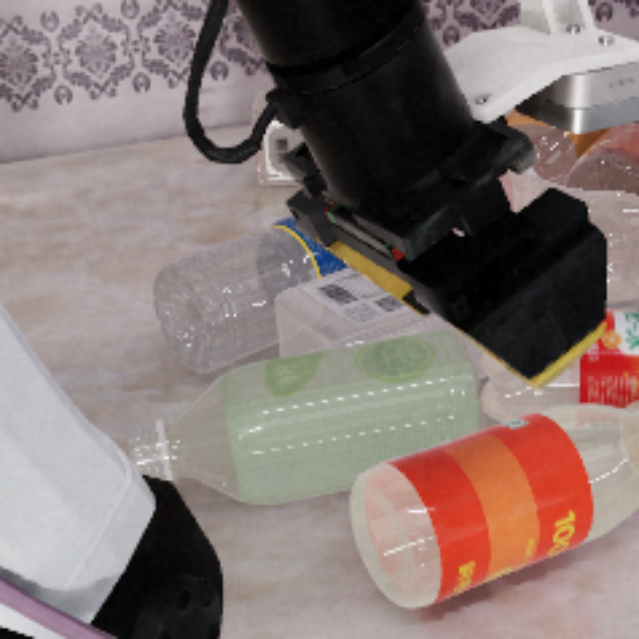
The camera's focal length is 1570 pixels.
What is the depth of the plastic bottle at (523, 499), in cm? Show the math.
Actual span ≈ 5.8 cm
Edges: (499, 424), (543, 557)
Span in the image = √((543 − 499)² + (557 − 424)²) = 140 px
Distance = focal length × actual span ÷ span in the image = 1570 × 5.8 ÷ 140 = 65.0 cm
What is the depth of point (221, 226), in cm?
103.9
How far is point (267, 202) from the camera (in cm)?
106.5
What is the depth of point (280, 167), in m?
1.07
